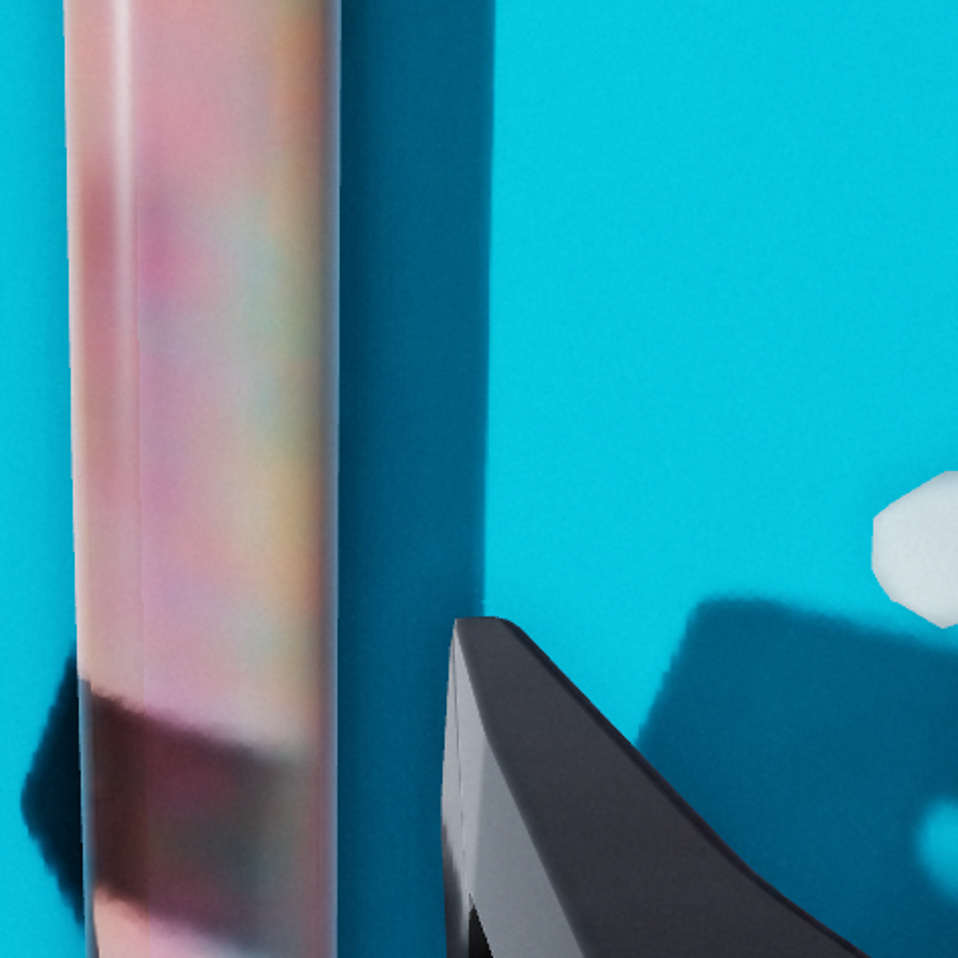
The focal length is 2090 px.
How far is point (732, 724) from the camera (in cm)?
12.7
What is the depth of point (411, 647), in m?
0.126
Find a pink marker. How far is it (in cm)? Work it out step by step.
Position in the image: (203, 857)
Endpoints: (75, 539), (337, 539)
Apparent size = 337 - 75 = 262 px
True size: about 1.4 cm
Depth = focal length * true size / apparent size = 2090 * 1.4 / 262 = 11.2 cm
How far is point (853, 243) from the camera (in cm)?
12.1
